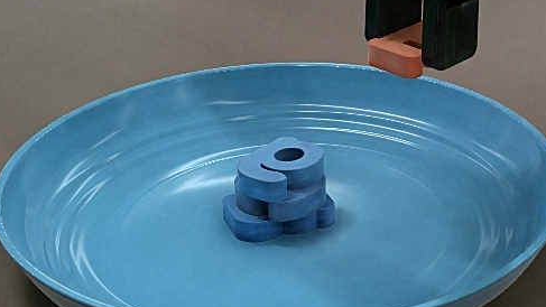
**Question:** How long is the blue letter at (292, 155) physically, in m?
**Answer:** 0.034 meters

